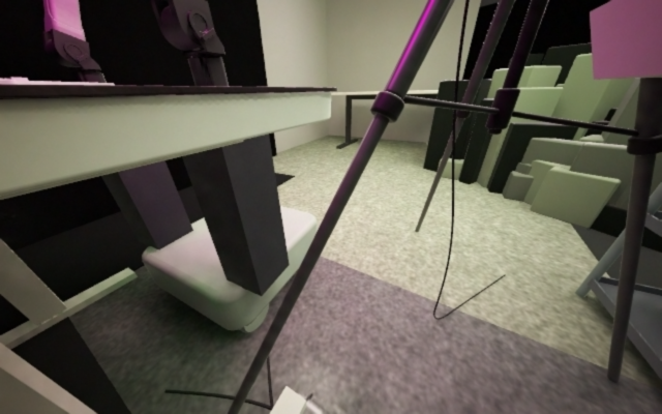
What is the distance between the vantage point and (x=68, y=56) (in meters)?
0.55

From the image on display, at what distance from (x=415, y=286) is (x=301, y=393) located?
0.58 metres

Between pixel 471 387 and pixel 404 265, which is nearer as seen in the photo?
pixel 471 387

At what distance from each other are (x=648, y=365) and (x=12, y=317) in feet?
7.16

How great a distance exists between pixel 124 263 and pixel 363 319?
3.923ft

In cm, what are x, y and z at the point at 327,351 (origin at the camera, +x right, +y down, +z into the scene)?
(-1.2, 47.0, 68.4)

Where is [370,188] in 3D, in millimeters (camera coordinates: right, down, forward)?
(344, -156, 1812)

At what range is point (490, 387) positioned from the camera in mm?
592

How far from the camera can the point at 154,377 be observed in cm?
63.0

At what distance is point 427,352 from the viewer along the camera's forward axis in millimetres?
675

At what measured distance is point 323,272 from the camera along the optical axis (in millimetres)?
981

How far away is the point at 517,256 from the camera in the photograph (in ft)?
3.46

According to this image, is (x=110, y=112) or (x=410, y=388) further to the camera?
(x=410, y=388)

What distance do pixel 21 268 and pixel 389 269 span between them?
4.392 ft

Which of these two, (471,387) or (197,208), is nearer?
(471,387)

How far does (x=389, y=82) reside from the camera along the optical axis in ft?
0.89

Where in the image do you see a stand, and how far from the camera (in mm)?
(408, 63), 258 mm

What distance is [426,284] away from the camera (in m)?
0.91
